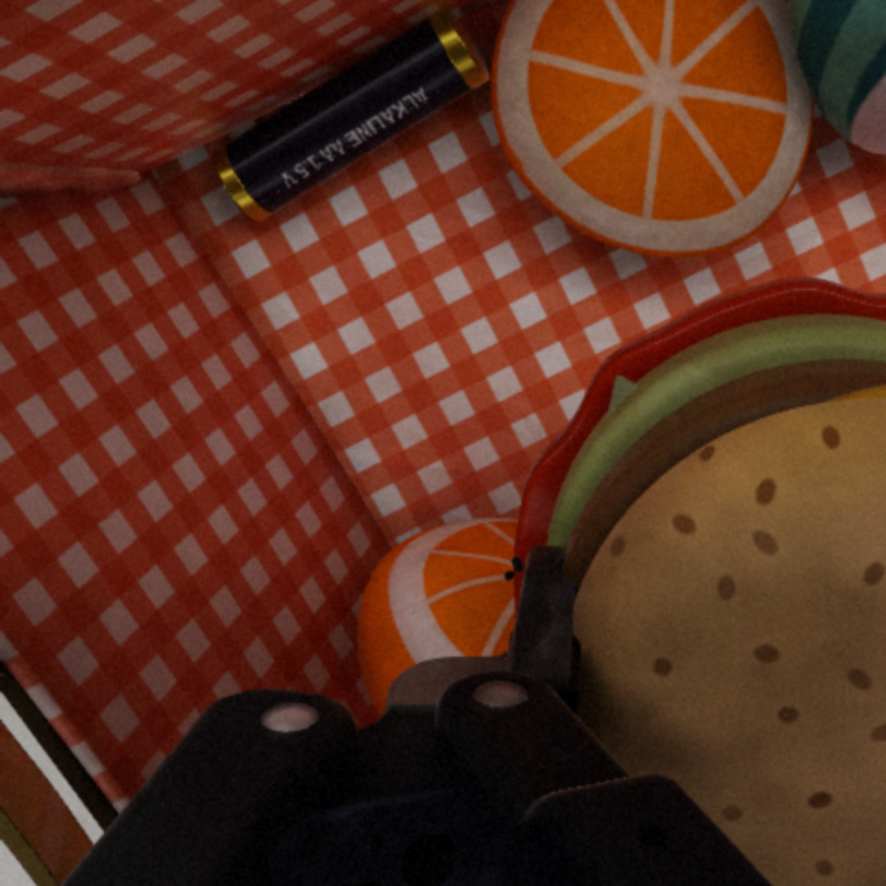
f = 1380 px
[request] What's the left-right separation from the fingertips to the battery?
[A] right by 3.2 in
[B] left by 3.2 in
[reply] B
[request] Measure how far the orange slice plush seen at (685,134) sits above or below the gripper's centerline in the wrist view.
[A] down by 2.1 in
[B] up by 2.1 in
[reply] B
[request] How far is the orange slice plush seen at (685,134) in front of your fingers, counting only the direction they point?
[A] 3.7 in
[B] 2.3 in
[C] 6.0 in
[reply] B
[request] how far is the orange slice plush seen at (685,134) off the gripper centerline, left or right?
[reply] Left by 0.6 in
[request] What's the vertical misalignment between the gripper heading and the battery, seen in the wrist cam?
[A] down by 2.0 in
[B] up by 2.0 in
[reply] B
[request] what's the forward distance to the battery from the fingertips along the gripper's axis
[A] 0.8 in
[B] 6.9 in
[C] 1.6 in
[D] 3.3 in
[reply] D
